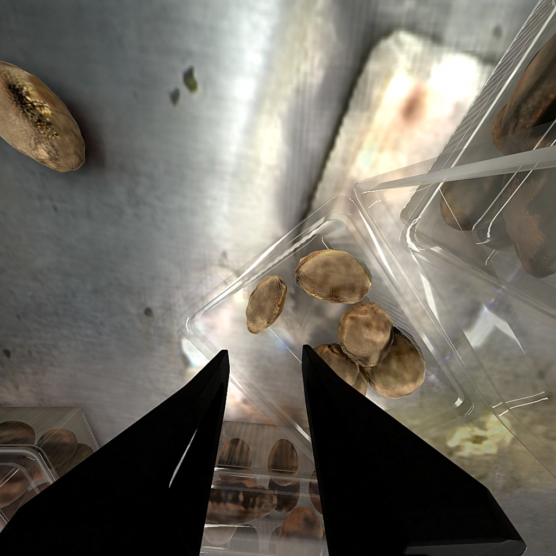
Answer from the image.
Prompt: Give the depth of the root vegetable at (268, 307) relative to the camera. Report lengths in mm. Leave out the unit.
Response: 142

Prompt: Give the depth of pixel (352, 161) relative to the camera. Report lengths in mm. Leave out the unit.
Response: 144

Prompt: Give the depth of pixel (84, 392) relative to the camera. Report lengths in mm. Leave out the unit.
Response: 219

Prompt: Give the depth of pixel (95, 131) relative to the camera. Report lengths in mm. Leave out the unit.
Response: 144

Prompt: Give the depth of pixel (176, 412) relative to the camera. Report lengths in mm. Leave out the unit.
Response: 61

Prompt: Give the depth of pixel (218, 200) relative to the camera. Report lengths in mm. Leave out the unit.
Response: 155

